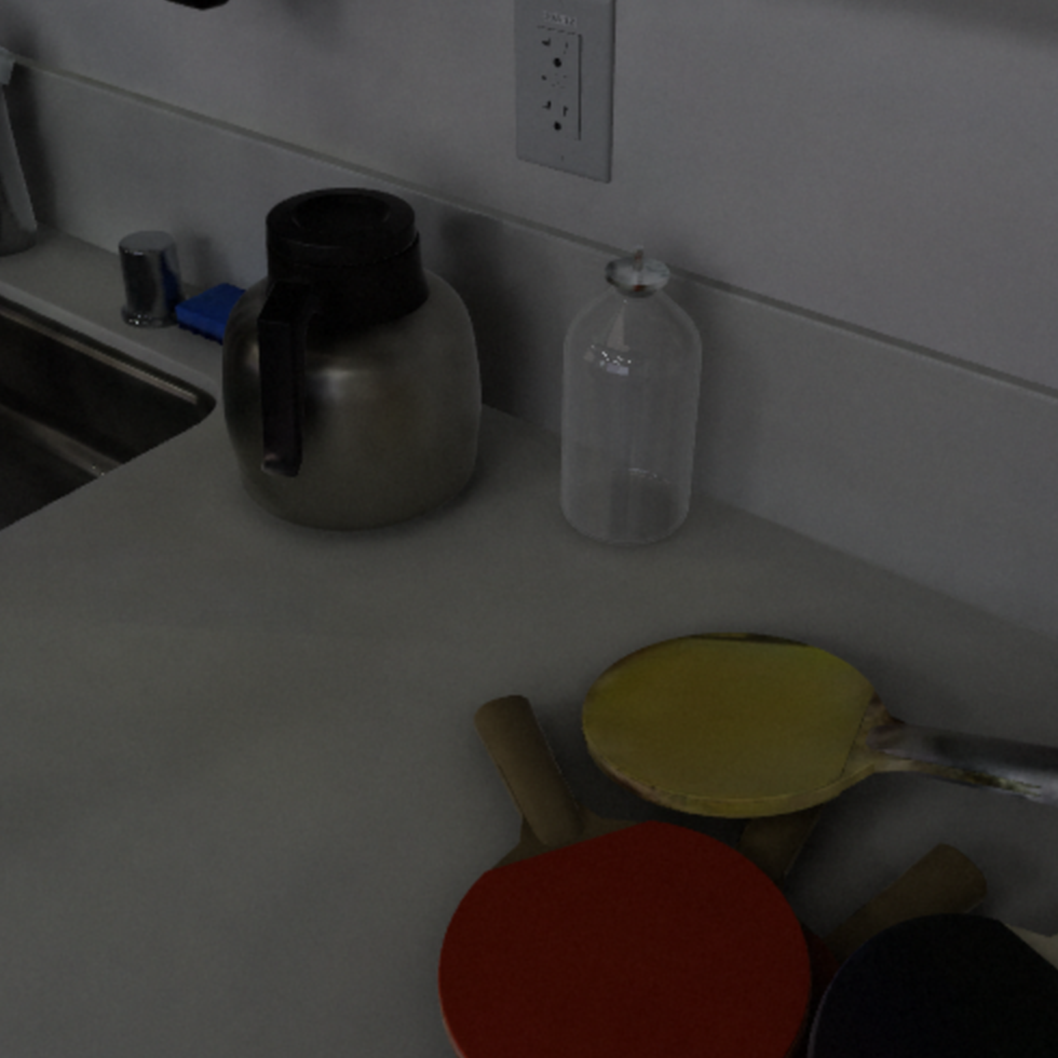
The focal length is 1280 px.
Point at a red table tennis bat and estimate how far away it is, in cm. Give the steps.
Position in the image: (635, 998)
Endpoints: (470, 886), (776, 886)
Span in pixels = 776 - 470 = 306 px
Real span ≈ 13.1 cm
Depth = focal length * real span / span in pixels = 1280 * 13.1 / 306 = 54.8 cm
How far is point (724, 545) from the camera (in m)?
0.82
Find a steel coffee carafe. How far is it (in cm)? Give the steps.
Position in the image: (374, 359)
Endpoints: (342, 265), (361, 531)
Span in pixels = sqrt((361 - 342)^2 + (531 - 265)^2) = 267 px
Real span ≈ 16.9 cm
Depth = focal length * real span / span in pixels = 1280 * 16.9 / 267 = 81.0 cm
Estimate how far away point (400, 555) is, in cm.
79.3
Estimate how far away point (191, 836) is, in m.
0.61
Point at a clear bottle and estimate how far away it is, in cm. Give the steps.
Position in the image: (648, 361)
Endpoints: (626, 546), (636, 246)
Span in pixels = sqrt((636 - 626)^2 + (546 - 246)^2) = 300 px
Real span ≈ 18.9 cm
Depth = focal length * real span / span in pixels = 1280 * 18.9 / 300 = 80.6 cm
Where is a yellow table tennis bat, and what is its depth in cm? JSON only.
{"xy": [668, 707], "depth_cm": 66.2}
